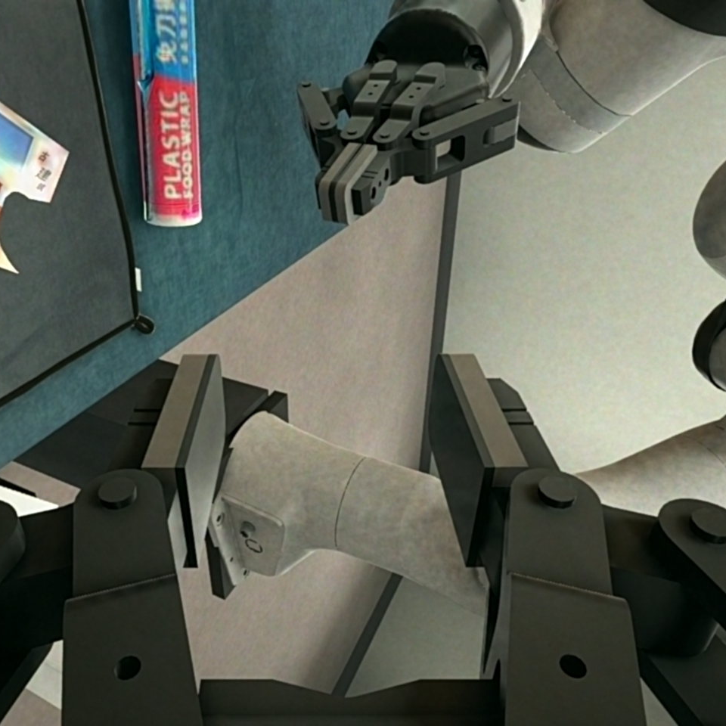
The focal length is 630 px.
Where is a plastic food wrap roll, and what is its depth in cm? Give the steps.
Position in the image: (175, 48)
Edge pixels: (137, 113), (197, 111)
Span in pixels = √((197 − 137)² + (113 − 111)²) = 60 px
Actual span ≈ 4.4 cm
Depth = focal length × actual span / span in pixels = 630 × 4.4 / 60 = 46.2 cm
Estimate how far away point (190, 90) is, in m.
0.462
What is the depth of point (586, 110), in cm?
42.9
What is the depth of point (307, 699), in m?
0.065
